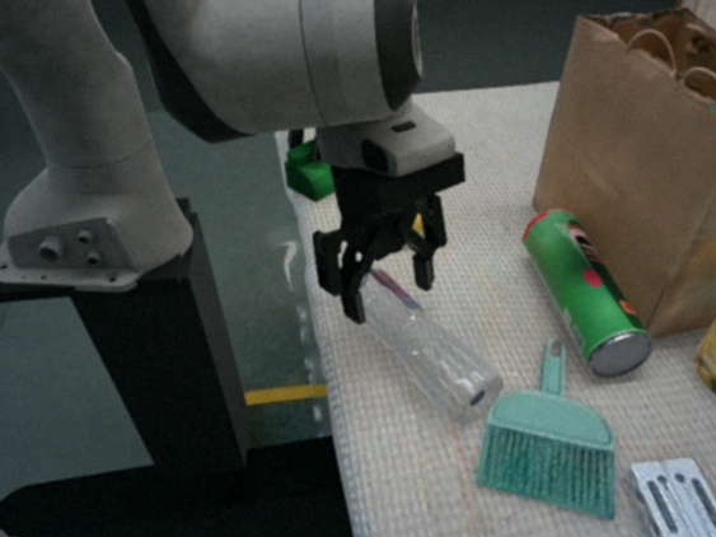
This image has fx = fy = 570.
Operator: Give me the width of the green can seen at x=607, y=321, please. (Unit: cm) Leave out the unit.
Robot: 6.9
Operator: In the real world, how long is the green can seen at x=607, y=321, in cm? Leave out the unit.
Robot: 21.8
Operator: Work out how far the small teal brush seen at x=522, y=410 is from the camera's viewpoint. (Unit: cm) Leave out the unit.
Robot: 56.4
